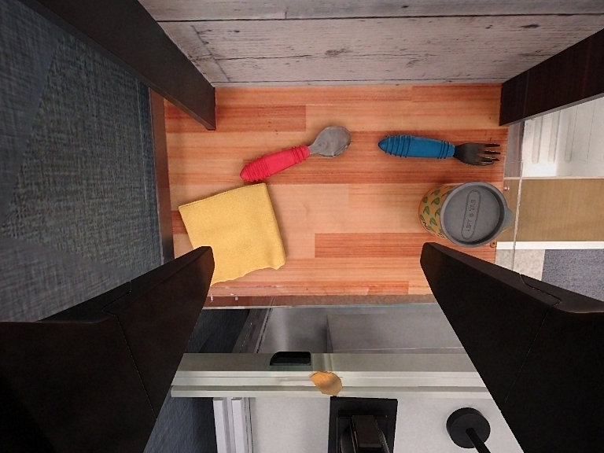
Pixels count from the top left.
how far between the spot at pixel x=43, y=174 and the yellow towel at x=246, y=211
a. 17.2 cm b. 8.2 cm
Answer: a.
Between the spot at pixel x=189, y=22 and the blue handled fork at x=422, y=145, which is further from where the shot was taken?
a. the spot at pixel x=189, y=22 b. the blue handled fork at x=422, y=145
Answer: b.
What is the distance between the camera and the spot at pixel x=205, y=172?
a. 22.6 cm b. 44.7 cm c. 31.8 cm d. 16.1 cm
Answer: c.
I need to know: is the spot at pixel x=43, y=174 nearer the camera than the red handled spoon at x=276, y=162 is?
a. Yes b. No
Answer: a.
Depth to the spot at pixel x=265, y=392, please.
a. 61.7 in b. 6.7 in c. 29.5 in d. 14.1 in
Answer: d.
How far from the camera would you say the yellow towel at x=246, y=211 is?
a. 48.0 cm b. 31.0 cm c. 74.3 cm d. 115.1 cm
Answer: b.
